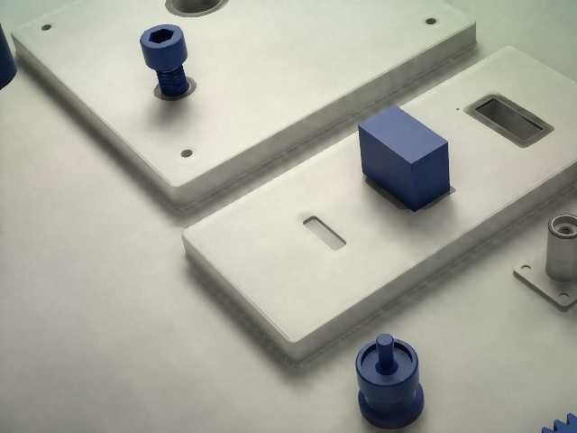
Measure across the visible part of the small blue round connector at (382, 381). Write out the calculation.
Actual size: about 1.3 cm
Endpoints: (359, 385), (419, 377)
Apparent size = sqrt((419 - 359)^2 + (385 - 377)^2) = 61 px
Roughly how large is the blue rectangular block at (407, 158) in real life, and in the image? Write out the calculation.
Actual size: about 2.9 cm
Endpoints: (360, 123), (449, 191)
Apparent size = sqrt((449 - 360)^2 + (191 - 123)^2) = 112 px
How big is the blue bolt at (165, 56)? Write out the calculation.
Actual size: about 2.2 cm
Endpoints: (158, 25), (176, 96)
Apparent size = sqrt((176 - 158)^2 + (96 - 25)^2) = 73 px
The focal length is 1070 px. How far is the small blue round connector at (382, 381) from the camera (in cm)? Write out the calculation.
Depth = focal length * actual size / apparent size = 1070 * 1.3 / 61 = 22.8 cm
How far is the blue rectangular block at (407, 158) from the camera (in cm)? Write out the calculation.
Depth = focal length * actual size / apparent size = 1070 * 2.9 / 112 = 27.7 cm
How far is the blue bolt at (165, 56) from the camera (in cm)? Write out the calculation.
Depth = focal length * actual size / apparent size = 1070 * 2.2 / 73 = 32.2 cm
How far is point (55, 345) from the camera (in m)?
0.264
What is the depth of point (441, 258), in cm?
26.2
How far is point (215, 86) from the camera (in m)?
0.320
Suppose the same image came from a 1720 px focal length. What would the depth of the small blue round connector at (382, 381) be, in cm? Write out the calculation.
Depth = focal length * actual size / apparent size = 1720 * 1.3 / 61 = 36.7 cm
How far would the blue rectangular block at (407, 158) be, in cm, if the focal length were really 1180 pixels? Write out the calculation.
Depth = focal length * actual size / apparent size = 1180 * 2.9 / 112 = 30.6 cm
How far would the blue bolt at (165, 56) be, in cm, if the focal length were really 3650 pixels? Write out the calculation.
Depth = focal length * actual size / apparent size = 3650 * 2.2 / 73 = 110.0 cm
